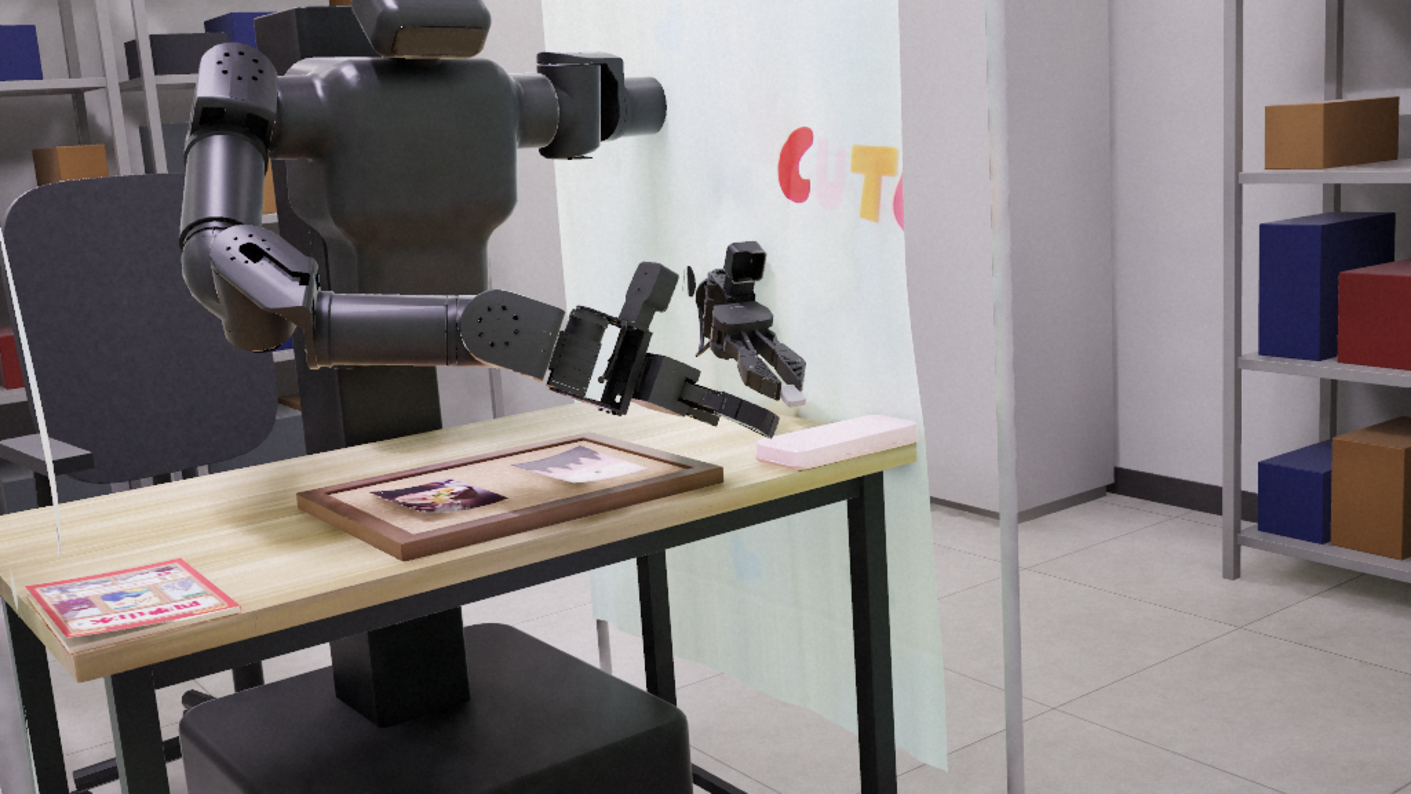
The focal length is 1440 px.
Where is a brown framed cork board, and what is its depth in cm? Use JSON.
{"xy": [335, 509], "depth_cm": 156.3}
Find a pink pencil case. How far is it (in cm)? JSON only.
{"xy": [780, 450], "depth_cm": 168.7}
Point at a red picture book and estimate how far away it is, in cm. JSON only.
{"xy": [139, 607], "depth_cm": 130.5}
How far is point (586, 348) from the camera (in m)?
1.532
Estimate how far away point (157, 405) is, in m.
2.689
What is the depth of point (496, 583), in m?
1.489
